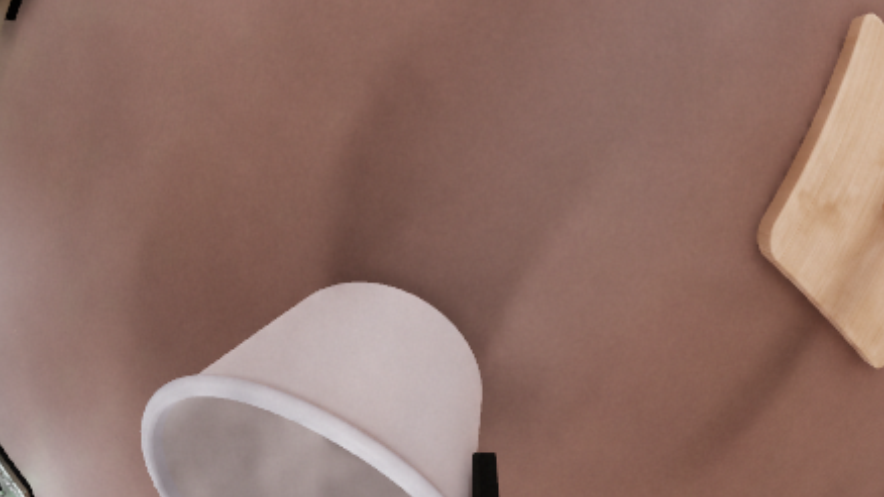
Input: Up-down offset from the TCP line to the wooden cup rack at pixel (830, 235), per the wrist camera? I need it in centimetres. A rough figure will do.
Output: 6 up
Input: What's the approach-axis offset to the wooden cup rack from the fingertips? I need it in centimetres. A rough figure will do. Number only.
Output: 6
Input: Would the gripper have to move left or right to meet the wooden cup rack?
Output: right
